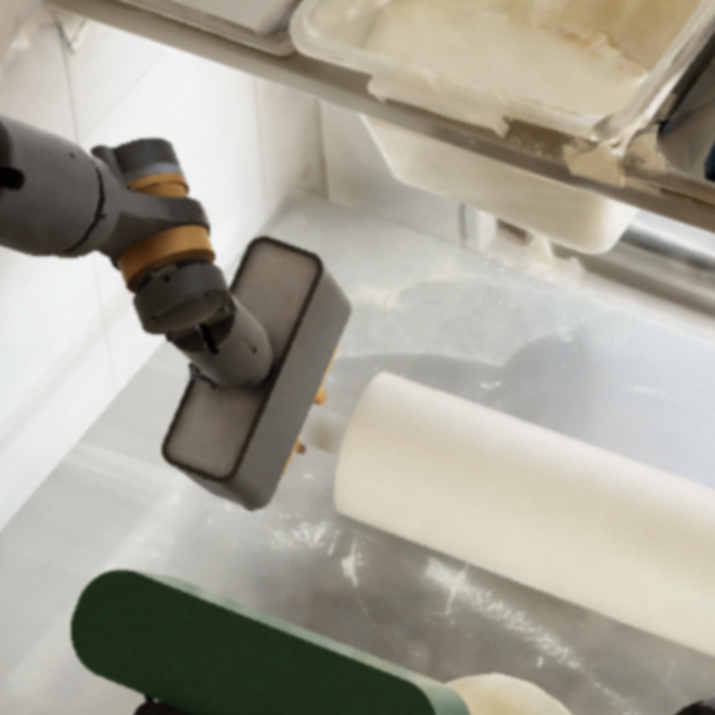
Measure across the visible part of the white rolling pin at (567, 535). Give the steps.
Physical span: about 9.0 cm
Edges: (547, 591), (599, 448)
Span in pixels = sqrt((599 - 547)^2 + (591 - 448)^2) = 152 px
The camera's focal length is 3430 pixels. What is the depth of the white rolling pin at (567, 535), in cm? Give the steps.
Depth = focal length * physical span / span in pixels = 3430 * 9.0 / 152 = 203.1 cm
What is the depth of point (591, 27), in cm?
193.4
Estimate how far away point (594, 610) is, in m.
2.027
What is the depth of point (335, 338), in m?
2.030
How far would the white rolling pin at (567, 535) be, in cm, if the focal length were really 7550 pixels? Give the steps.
Depth = focal length * physical span / span in pixels = 7550 * 9.0 / 152 = 447.0 cm
